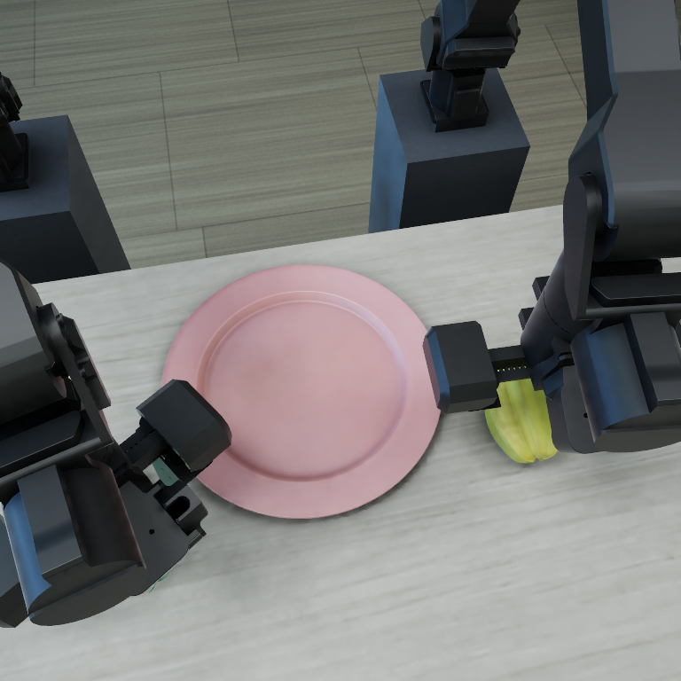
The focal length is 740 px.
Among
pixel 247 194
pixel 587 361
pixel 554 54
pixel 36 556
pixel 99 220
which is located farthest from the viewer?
pixel 554 54

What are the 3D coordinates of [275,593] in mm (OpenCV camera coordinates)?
(-51, 198, 577)

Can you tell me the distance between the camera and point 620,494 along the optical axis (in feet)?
2.03

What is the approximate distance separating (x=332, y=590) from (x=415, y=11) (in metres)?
1.74

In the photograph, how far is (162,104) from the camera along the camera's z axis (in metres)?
1.77

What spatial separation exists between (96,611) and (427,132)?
62.1 centimetres

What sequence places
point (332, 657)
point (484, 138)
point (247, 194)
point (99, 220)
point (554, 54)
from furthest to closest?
1. point (554, 54)
2. point (247, 194)
3. point (99, 220)
4. point (484, 138)
5. point (332, 657)

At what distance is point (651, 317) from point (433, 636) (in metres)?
0.31

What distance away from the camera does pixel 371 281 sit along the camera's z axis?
2.309 feet

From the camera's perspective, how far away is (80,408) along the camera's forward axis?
396 mm

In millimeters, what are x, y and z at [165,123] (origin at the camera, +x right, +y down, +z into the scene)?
(-413, -511, 1735)

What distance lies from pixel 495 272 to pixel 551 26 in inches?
57.72

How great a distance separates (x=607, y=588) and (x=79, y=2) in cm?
196.4

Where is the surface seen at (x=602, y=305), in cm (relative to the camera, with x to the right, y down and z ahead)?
(13.9, -1.9, 39.1)

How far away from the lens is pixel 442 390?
0.51m

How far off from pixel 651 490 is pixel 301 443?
0.30m

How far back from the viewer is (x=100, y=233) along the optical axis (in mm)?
907

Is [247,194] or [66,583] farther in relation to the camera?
[247,194]

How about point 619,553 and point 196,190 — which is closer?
point 619,553

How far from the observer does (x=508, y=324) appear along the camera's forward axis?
70.0cm

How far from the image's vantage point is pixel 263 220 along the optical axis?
1599mm

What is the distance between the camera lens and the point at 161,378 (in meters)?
0.67

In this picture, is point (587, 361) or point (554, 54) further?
point (554, 54)
